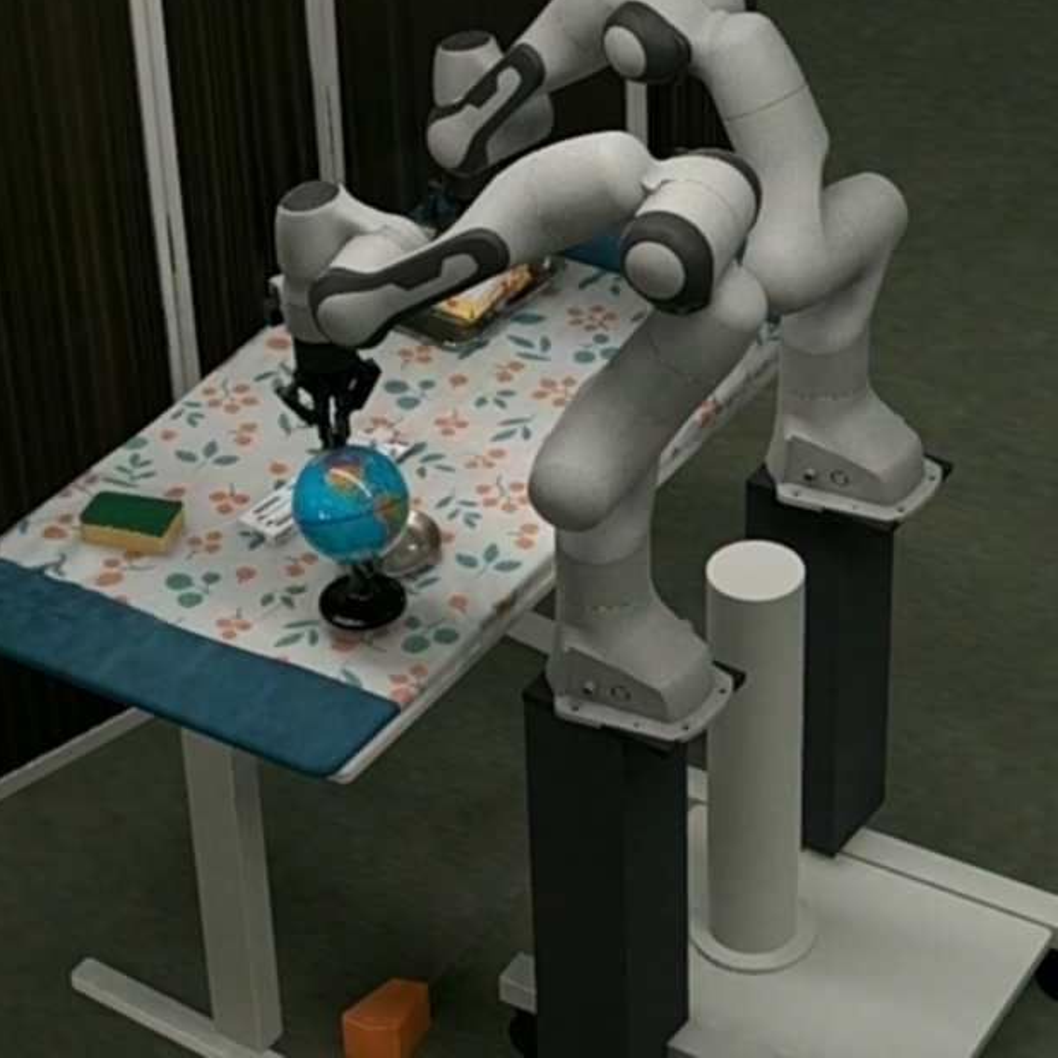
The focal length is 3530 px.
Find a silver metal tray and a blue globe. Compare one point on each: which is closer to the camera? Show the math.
Silver metal tray: pixel (552, 264), depth ~ 491.9 cm
Blue globe: pixel (360, 495), depth ~ 412.5 cm
Compare the depths: 412.5 < 491.9
Answer: blue globe
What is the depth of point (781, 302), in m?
4.228
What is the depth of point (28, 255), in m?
4.666
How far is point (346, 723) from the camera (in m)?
4.134
